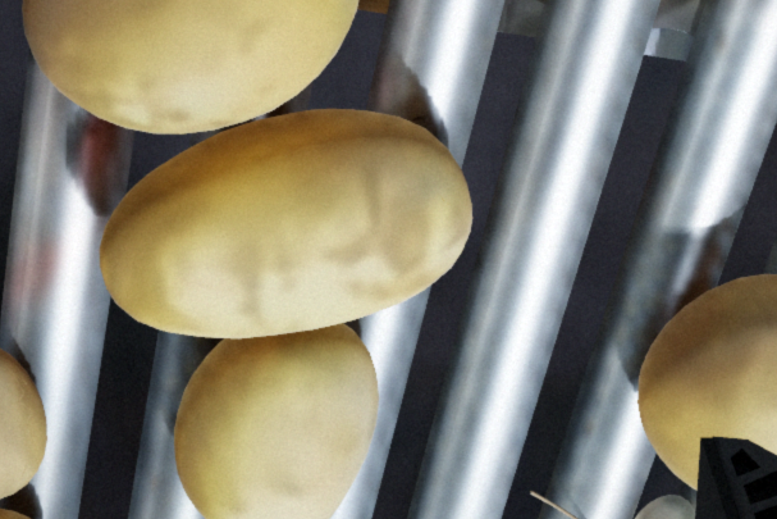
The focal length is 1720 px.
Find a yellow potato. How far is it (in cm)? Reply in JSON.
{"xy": [351, 200], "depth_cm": 30.1}
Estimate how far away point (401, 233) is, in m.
0.308
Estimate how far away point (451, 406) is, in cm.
37.1
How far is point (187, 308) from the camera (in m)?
0.305
